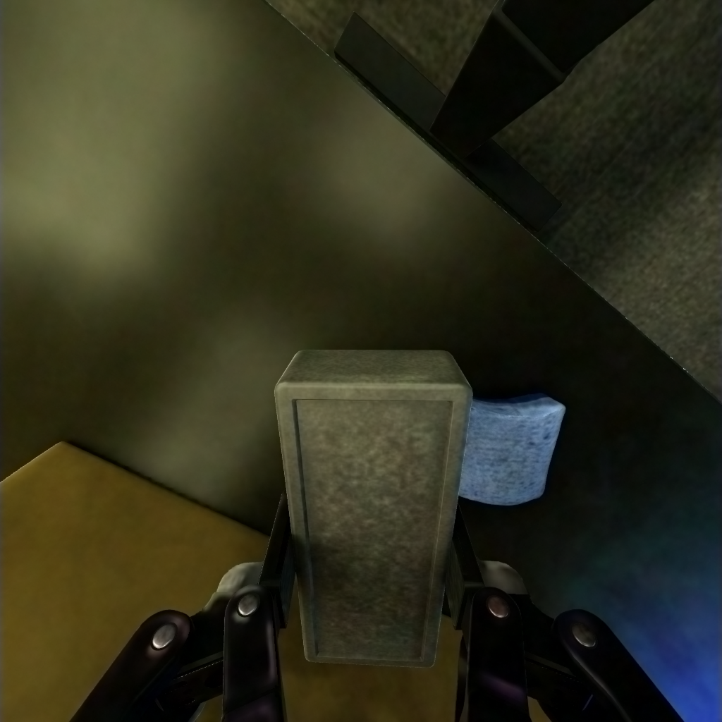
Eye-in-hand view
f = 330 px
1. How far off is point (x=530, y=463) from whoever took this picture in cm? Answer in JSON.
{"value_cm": 19.0}
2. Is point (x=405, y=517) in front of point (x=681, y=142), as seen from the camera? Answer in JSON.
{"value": true}
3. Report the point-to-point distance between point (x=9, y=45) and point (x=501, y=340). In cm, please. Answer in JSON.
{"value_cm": 26.8}
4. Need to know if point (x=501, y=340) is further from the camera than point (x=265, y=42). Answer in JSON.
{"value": true}
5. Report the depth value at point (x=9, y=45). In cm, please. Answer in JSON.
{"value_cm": 14.4}
